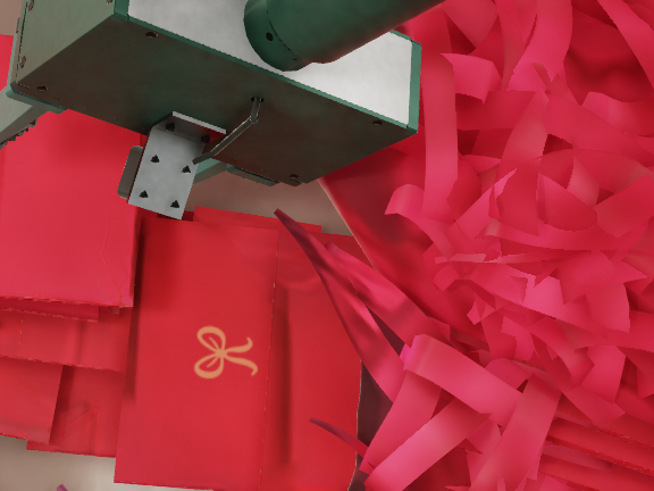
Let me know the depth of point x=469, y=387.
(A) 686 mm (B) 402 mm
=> A
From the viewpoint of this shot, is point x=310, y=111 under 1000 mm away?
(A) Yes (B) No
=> A
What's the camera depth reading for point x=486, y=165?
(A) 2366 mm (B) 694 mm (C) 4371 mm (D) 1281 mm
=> B
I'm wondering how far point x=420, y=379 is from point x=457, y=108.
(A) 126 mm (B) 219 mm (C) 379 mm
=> A
